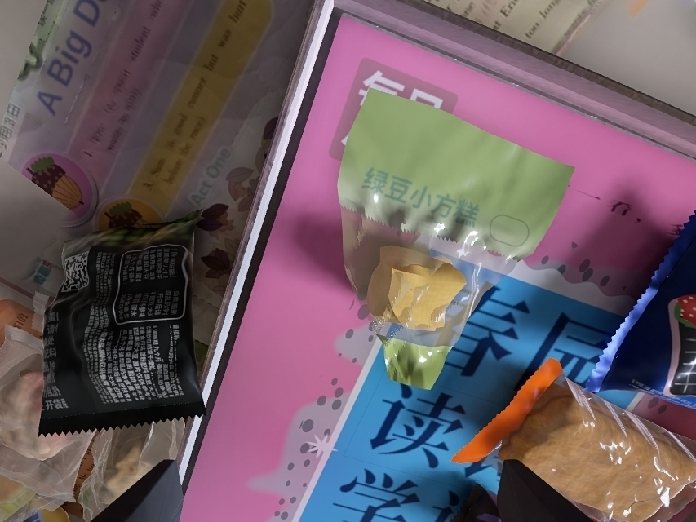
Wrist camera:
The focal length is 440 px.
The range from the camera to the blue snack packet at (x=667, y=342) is 0.153m.
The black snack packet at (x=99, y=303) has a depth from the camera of 0.142m.
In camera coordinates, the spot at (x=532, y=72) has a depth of 0.127m.
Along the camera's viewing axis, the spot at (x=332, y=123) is 0.144m out.
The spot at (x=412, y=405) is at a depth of 0.189m.
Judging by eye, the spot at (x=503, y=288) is 0.169m from the camera.
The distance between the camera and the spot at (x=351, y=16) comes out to 0.135m.
